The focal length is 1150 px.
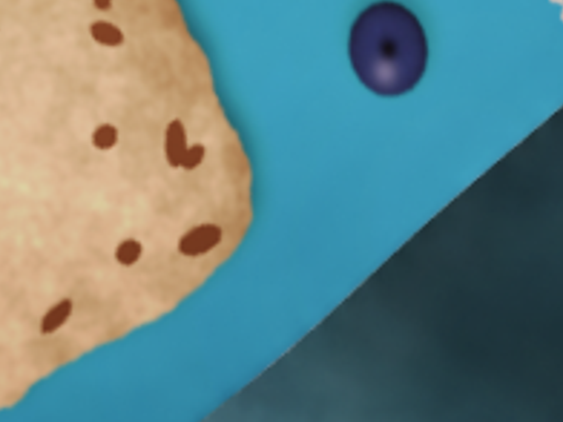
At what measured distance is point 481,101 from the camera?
0.126 metres

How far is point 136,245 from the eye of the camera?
0.103 meters

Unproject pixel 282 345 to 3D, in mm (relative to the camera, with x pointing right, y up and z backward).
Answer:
(0, -13, -110)

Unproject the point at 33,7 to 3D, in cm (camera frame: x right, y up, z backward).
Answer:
(-2.2, 1.8, -10.0)

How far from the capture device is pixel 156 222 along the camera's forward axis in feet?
0.343

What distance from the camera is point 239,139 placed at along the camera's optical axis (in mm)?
110

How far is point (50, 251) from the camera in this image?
9.9cm

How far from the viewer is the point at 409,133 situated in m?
0.121

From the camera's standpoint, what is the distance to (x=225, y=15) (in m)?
0.111

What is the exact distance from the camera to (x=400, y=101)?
0.120 metres

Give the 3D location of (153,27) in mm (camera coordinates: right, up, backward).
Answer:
(-12, 17, -106)

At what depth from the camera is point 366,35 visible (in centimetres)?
11.9

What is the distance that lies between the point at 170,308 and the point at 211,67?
0.076 ft
